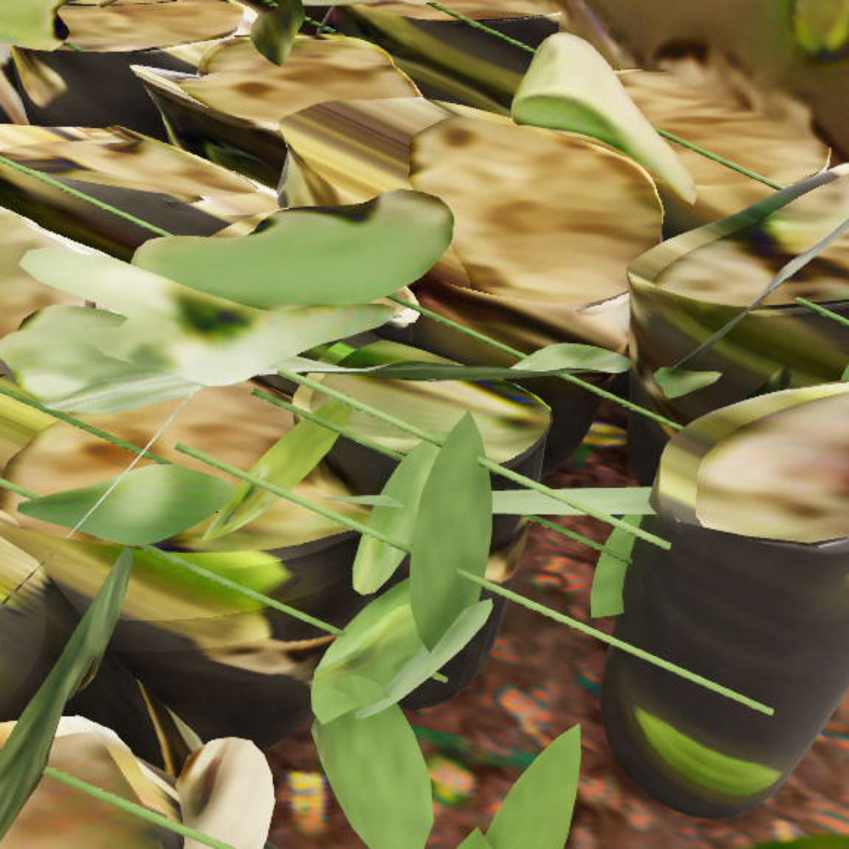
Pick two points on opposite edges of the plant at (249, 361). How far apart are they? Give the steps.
True size ≈ 19.1 cm
Edges: (20, 323), (551, 413)
Apparent size = √((551 − 20)² + (413 − 323)²) = 539 px
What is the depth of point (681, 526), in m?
0.271
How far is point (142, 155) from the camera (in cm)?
49.1
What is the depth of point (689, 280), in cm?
41.3
